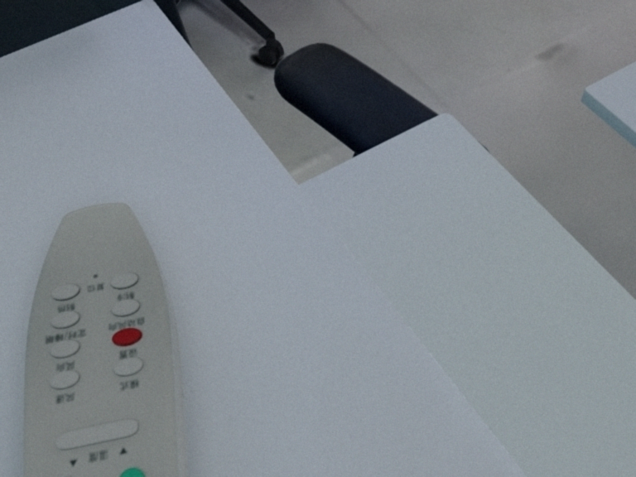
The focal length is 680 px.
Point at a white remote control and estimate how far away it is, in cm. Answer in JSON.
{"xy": [91, 313], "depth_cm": 19.4}
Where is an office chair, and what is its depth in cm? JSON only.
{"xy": [237, 7], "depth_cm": 171.7}
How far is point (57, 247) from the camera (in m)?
0.207
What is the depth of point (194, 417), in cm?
19.4
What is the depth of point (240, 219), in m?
0.231
